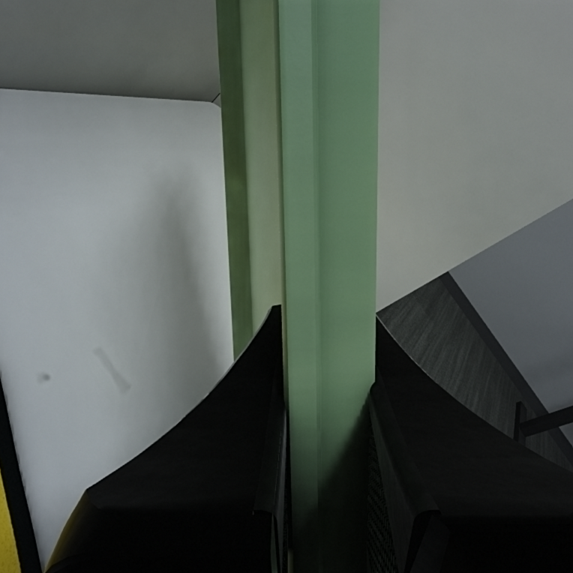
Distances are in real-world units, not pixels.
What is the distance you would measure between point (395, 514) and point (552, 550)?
0.057 feet

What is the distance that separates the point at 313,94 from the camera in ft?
0.211

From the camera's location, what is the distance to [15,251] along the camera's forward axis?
0.353m

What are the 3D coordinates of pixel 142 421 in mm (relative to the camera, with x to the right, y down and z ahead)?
(-111, 104, 356)

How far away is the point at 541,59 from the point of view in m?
0.509

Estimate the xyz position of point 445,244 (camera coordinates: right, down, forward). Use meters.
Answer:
(0.209, -0.055, 0.612)

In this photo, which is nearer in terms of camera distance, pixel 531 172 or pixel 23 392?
pixel 23 392

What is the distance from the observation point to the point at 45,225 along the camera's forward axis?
1.257 ft

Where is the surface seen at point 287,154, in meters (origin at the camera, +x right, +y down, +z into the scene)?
(0.000, -0.018, 0.065)

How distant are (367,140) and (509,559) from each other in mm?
56

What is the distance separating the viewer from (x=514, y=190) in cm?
55.7

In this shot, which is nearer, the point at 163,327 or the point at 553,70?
the point at 163,327

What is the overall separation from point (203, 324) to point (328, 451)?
15.13 inches

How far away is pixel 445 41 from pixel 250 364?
0.584 m

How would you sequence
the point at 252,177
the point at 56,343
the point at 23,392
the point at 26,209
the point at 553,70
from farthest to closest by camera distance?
the point at 553,70
the point at 26,209
the point at 56,343
the point at 23,392
the point at 252,177

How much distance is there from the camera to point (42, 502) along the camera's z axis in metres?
0.284

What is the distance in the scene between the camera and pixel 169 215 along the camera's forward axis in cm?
49.6

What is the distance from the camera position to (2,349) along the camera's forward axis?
1.023ft

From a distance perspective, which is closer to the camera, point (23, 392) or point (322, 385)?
point (322, 385)

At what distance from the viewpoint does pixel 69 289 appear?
1.211 ft

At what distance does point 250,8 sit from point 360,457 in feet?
0.711

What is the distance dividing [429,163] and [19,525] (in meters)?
0.553

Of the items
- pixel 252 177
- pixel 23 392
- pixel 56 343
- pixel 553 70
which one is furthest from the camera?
pixel 553 70
